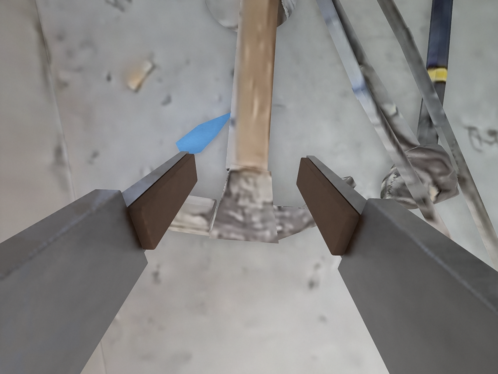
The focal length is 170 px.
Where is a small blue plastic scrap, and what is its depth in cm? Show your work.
Pixel: (190, 144)
Opposite edges: (199, 124), (211, 140)
Size in pixels = sqrt((211 - 199)^2 + (140 - 124)^2) = 20 px
Actual size: about 1.6 cm
Depth = focal length * actual size / size in pixels = 170 * 1.6 / 20 = 13.6 cm
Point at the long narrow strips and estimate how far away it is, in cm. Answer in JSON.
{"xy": [345, 53], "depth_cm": 10.2}
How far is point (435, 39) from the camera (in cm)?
13.1
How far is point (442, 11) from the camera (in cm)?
13.1
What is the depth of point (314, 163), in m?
0.074
